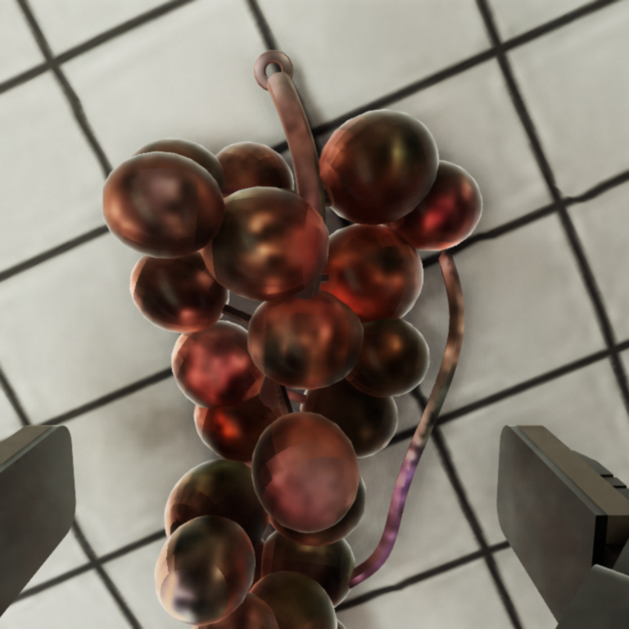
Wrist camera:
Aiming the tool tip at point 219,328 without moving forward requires 15 millimetres left and 27 millimetres up.
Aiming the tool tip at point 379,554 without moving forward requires 21 millimetres right and 28 millimetres down.
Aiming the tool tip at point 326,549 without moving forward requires 8 millimetres right and 24 millimetres down.
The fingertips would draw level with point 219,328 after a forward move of 7 millimetres.
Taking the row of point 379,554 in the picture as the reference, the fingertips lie above it.
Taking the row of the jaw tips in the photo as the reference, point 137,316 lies above it.
